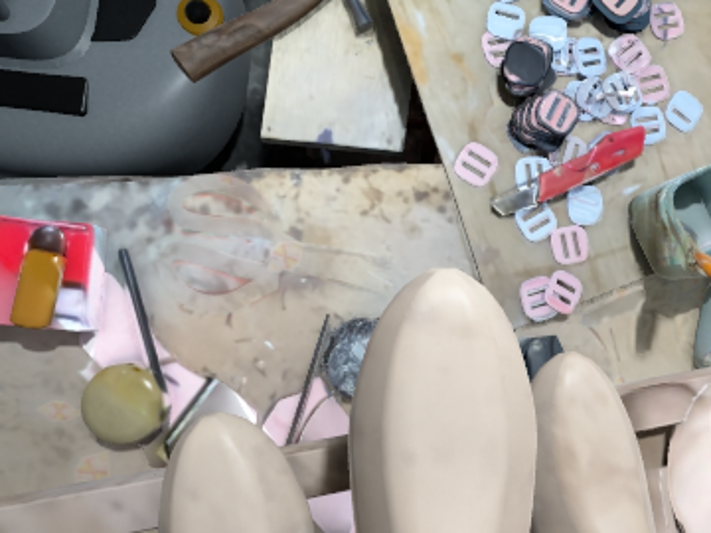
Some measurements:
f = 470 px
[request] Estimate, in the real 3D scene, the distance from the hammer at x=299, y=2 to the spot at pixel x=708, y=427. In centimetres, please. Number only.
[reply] 58.1
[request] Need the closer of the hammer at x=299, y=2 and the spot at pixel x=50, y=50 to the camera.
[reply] hammer at x=299, y=2
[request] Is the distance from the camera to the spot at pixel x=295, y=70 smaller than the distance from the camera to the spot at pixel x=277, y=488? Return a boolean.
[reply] false
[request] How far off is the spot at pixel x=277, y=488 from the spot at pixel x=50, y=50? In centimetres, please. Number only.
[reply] 83.5
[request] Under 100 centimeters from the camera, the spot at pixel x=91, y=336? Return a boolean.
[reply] true
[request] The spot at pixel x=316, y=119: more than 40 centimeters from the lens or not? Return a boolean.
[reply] true
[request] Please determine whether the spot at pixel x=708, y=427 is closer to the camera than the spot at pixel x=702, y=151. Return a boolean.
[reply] true
